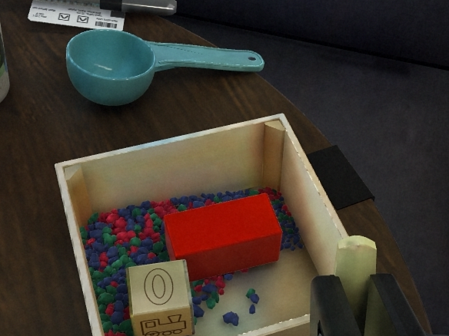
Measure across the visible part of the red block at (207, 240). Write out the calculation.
Physical size ≈ 6.2 cm
Opposite edges: (167, 250), (279, 225)
Size in pixels = √((279 − 167)² + (250 − 225)²) = 115 px
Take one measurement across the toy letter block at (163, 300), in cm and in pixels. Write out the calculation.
Physical size ≈ 3.1 cm
Opposite edges: (129, 305), (191, 296)
Size in pixels = √((191 − 129)² + (305 − 296)²) = 63 px
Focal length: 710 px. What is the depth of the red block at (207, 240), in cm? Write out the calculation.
Distance from the camera = focal length × physical size ÷ size in pixels = 710 × 6.2 ÷ 115 = 38.3 cm
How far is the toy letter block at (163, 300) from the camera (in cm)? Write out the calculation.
Distance from the camera = focal length × physical size ÷ size in pixels = 710 × 3.1 ÷ 63 = 34.9 cm
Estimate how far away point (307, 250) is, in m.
0.41
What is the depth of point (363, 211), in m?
0.44
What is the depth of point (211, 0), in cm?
152.3
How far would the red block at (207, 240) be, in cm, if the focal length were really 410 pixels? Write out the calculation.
Distance from the camera = focal length × physical size ÷ size in pixels = 410 × 6.2 ÷ 115 = 22.1 cm
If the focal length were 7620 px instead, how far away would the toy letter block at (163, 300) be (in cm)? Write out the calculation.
Distance from the camera = focal length × physical size ÷ size in pixels = 7620 × 3.1 ÷ 63 = 375.0 cm
